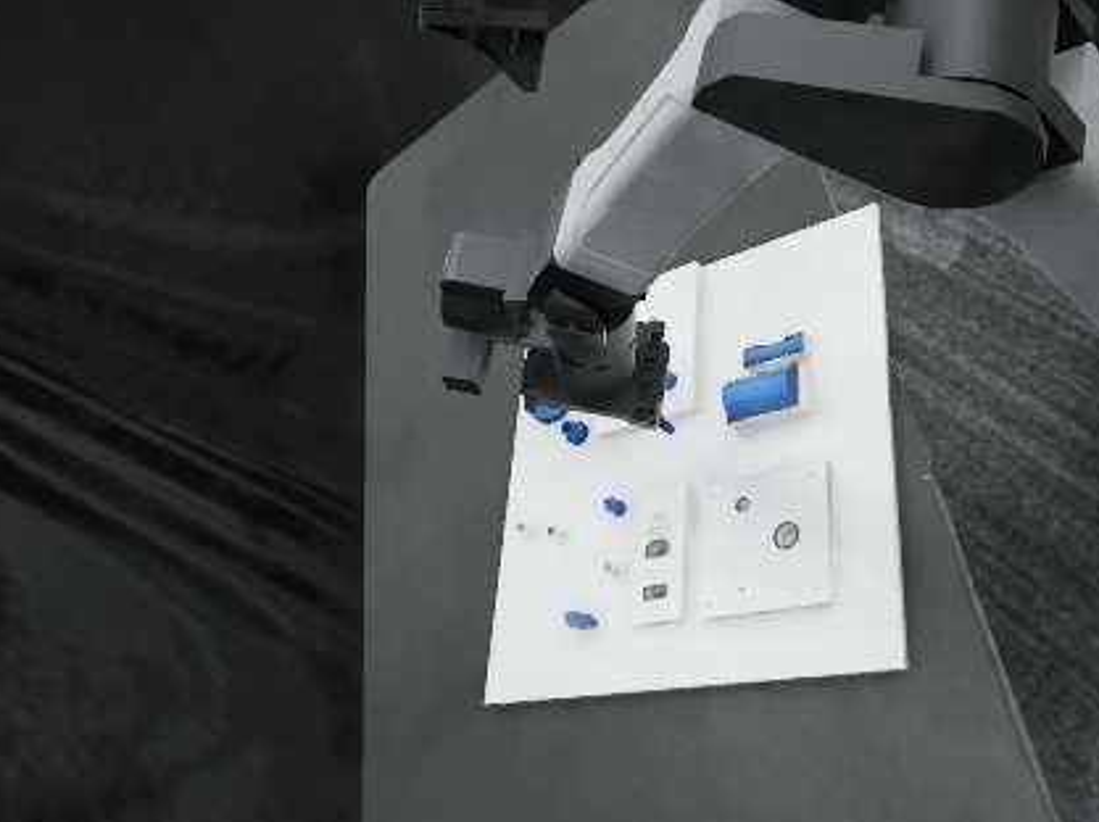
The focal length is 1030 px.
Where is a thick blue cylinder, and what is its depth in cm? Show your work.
Position in the image: (747, 393)
Edge pixels: (722, 405), (795, 384)
Size in the image = √((795 - 722)² + (405 - 384)²) = 76 px
True size ≈ 6.1 cm
Depth = focal length × true size / size in the image = 1030 × 6.1 / 76 = 82.7 cm
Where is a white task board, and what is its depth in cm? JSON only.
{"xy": [710, 594], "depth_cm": 79.3}
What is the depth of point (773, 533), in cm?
77.8
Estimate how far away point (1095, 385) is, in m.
1.444
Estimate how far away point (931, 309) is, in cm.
166.3
